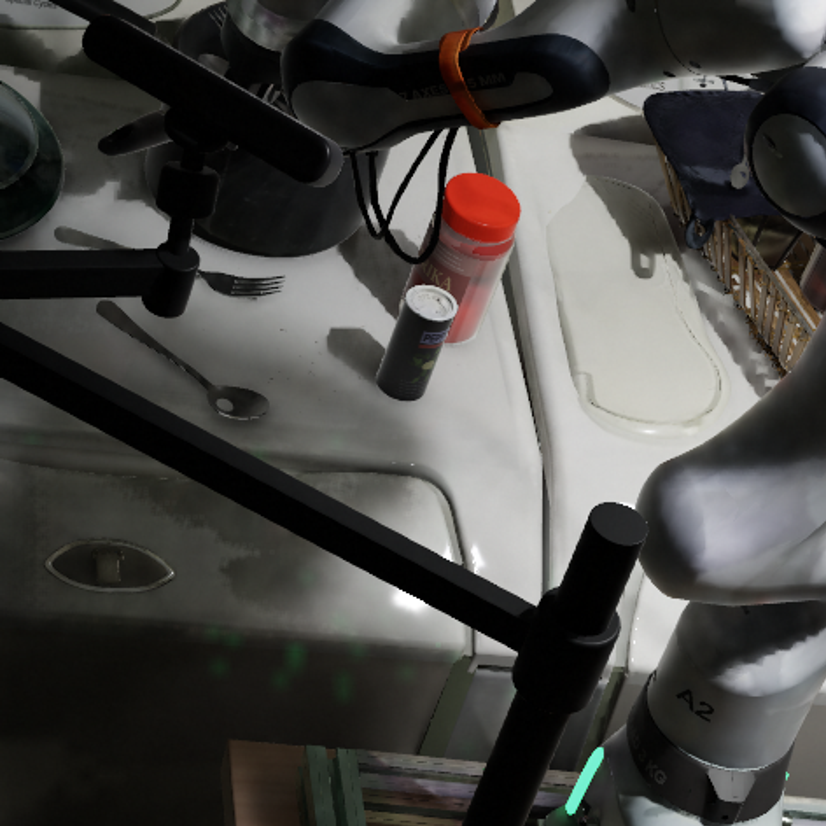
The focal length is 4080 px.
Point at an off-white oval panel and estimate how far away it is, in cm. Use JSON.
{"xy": [618, 261], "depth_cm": 337.5}
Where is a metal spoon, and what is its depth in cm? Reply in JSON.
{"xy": [109, 312], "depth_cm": 315.7}
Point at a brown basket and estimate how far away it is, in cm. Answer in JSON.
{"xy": [772, 284], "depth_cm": 326.1}
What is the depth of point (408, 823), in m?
3.020
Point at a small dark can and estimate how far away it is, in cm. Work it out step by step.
Location: (410, 371)
Edge pixels: (395, 398), (437, 287)
Apparent size = √((437 − 395)² + (398 − 287)²) = 119 px
Real size ≈ 9.6 cm
Depth = focal length × real size / apparent size = 4080 × 9.6 / 119 = 329.1 cm
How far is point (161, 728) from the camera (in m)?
3.121
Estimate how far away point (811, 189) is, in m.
2.533
